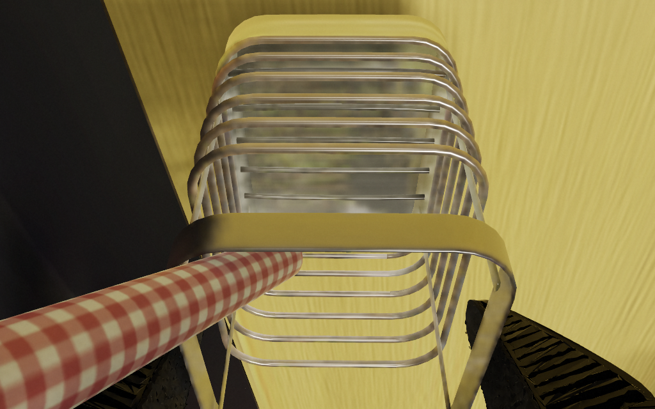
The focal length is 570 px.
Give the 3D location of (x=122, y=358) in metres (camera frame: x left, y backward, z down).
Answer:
(0.029, -0.081, 0.022)

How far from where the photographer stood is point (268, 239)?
0.112 m

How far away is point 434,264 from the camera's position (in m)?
0.210

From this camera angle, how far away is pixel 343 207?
238 millimetres

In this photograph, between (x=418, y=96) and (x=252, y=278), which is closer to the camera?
(x=252, y=278)

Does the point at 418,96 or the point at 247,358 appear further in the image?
the point at 247,358

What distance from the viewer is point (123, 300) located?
0.283 ft

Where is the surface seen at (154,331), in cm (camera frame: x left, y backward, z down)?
(2.7, -8.8, 2.0)

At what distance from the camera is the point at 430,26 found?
17.8cm

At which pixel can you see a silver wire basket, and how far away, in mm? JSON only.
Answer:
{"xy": [298, 167], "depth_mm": 222}

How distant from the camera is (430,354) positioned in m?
0.198

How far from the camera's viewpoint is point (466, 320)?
16.8 centimetres

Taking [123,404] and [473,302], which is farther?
[473,302]

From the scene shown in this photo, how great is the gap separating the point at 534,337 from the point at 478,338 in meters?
0.014

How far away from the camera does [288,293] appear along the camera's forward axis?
22.4 centimetres

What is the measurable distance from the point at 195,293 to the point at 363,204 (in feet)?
0.468

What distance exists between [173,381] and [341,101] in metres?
0.081

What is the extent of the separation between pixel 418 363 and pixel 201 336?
79 mm
